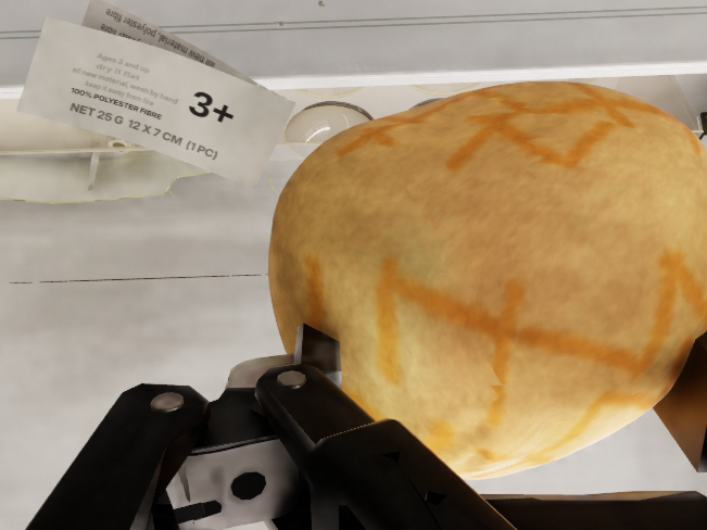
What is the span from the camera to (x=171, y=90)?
0.486 ft

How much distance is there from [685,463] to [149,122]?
312 mm

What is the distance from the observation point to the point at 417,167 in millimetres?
136

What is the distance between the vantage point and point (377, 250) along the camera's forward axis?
0.441 ft

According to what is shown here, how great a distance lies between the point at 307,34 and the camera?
0.863ft

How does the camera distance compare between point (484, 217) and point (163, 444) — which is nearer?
point (163, 444)

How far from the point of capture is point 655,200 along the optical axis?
131 mm

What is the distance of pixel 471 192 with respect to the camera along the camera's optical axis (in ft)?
0.43

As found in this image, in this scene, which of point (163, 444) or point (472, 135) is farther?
point (472, 135)

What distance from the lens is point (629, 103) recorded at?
144 mm

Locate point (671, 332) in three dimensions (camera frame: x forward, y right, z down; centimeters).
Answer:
(13.4, 5.3, 1.1)

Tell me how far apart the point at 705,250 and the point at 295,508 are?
0.08 m

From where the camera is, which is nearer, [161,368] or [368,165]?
[368,165]

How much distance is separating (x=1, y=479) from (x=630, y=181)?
33.3 cm

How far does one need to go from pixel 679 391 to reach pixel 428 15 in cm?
16.3

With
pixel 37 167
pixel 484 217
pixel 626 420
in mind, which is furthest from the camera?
pixel 37 167

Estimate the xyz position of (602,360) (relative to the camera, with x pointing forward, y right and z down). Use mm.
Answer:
(132, 41, 16)

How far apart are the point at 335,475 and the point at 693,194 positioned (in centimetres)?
8.0

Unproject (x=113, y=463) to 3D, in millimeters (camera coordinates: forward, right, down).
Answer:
(102, -31, 26)

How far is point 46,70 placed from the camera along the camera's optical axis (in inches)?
5.75

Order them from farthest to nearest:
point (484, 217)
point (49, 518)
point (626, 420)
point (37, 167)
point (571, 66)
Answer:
point (37, 167)
point (571, 66)
point (626, 420)
point (484, 217)
point (49, 518)

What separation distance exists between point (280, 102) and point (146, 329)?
10.92 inches

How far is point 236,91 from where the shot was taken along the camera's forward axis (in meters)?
0.15
